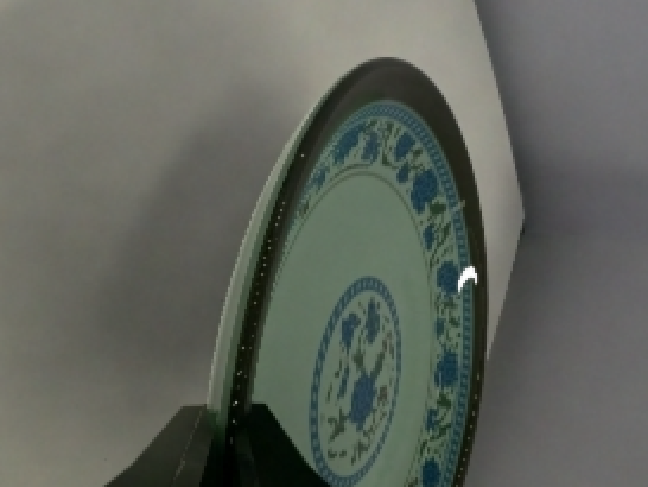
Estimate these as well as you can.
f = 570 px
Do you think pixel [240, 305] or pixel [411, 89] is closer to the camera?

pixel [240, 305]

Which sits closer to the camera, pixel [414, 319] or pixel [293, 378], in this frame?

pixel [293, 378]

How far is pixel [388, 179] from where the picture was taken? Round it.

15 cm

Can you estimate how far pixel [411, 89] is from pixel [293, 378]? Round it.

7 cm

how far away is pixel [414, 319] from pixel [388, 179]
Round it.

5 cm

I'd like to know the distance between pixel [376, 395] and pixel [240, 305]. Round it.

9 cm

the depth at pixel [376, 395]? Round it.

15 cm

